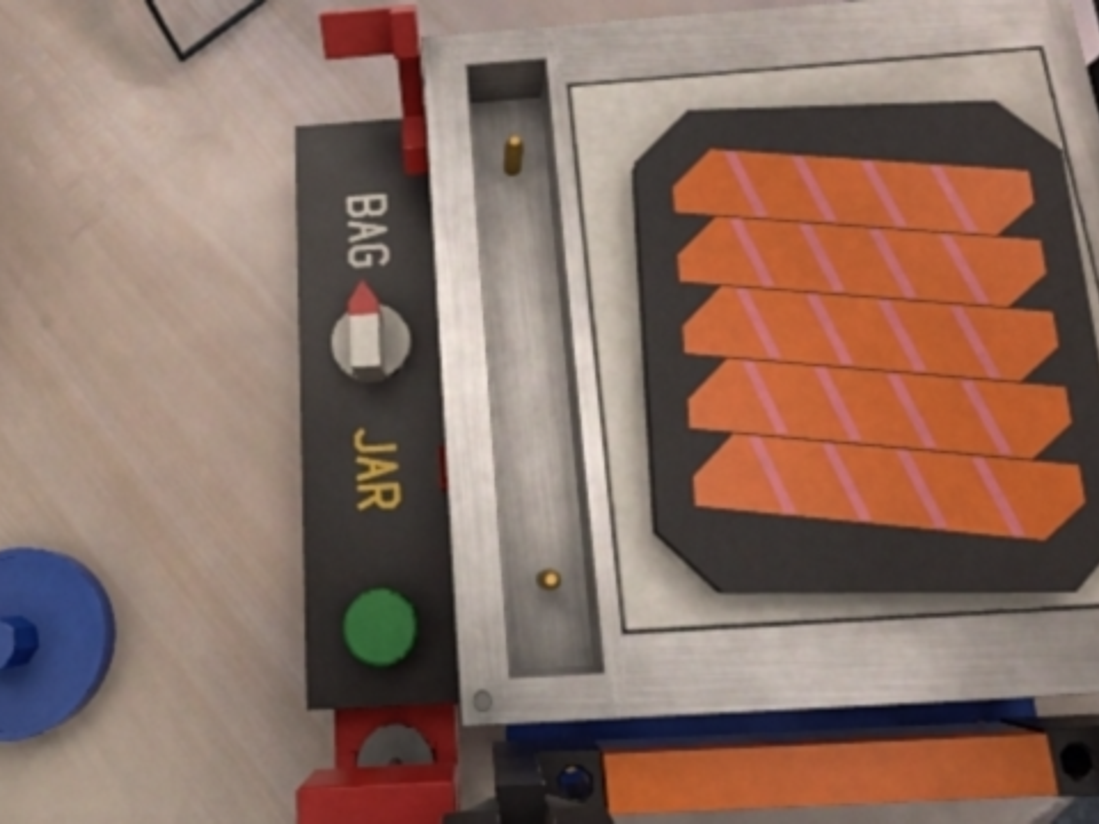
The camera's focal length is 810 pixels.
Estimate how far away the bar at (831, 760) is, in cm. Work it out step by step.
Real span: about 2.2 cm
Edge pixels: (831, 730), (833, 805)
Apparent span = sqrt((833 - 831)^2 + (805 - 730)^2) = 75 px
Distance = focal length * real span / apparent span = 810 * 2.2 / 75 = 23.8 cm
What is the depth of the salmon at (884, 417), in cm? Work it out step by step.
Real span: about 14.6 cm
Edge pixels: (866, 103), (894, 592)
Apparent span = sqrt((894 - 866)^2 + (592 - 103)^2) = 490 px
Distance = focal length * real span / apparent span = 810 * 14.6 / 490 = 24.1 cm
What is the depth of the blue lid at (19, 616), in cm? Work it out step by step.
Real span: about 6.9 cm
Edge pixels: (19, 547), (19, 739)
Apparent span = 739 - 547 = 192 px
Distance = focal length * real span / apparent span = 810 * 6.9 / 192 = 29.1 cm
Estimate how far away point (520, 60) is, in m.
0.265
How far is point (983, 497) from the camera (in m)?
0.221
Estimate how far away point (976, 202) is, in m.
0.239
